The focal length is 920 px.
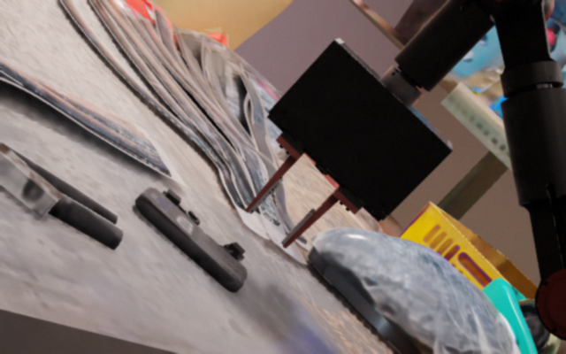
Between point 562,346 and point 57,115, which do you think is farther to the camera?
point 562,346

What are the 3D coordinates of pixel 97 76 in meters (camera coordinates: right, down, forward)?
(-0.205, -0.111, 1.020)

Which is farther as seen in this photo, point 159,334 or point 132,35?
point 132,35

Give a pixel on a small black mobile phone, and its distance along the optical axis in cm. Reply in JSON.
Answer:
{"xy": [157, 210], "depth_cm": 74.5}

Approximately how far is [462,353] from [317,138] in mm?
311

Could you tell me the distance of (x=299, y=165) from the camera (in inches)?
61.09

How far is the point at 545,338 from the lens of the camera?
121.9 centimetres

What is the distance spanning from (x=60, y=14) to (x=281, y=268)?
448mm

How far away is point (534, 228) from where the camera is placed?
77.4 centimetres

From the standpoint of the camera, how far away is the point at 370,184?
0.809 m

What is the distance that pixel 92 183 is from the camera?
0.726 metres

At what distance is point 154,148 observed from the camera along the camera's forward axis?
2.936ft

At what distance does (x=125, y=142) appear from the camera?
837 mm

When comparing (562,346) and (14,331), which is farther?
(562,346)

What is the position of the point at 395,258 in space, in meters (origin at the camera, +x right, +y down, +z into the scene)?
(0.123, 0.089, 1.004)

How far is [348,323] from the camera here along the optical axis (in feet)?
3.099

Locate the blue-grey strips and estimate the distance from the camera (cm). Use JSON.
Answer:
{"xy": [151, 39], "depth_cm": 139.0}

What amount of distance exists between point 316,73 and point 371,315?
311 mm

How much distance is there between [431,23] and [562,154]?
0.156 m

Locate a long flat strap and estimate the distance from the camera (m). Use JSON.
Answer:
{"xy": [98, 127], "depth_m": 0.806}
